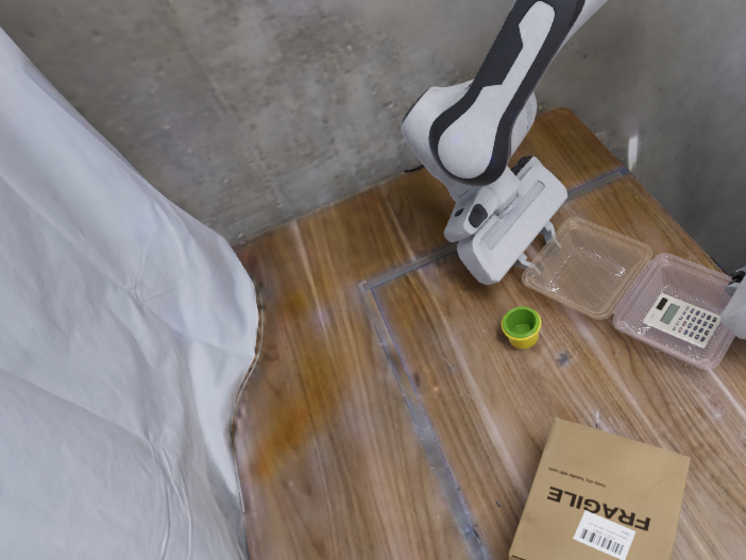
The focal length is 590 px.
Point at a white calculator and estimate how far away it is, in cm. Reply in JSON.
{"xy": [705, 322], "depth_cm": 77.9}
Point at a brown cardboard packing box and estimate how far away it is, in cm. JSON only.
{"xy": [583, 520], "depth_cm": 59.6}
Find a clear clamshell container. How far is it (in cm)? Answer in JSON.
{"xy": [606, 280], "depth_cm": 85.7}
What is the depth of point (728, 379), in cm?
74.3
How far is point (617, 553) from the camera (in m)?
0.57
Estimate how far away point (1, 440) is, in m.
0.42
